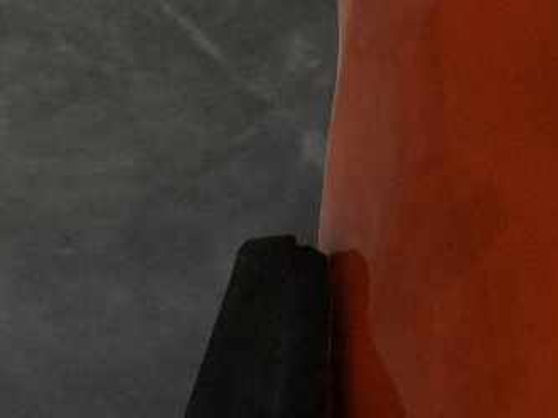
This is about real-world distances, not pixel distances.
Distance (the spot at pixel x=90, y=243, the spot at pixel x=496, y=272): 8 in
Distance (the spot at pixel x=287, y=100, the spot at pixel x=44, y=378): 4 in
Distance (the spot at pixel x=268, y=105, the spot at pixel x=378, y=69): 5 in
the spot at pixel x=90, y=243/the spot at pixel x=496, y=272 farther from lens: the spot at pixel x=90, y=243
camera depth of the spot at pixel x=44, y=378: 13 in
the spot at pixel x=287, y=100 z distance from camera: 10 in
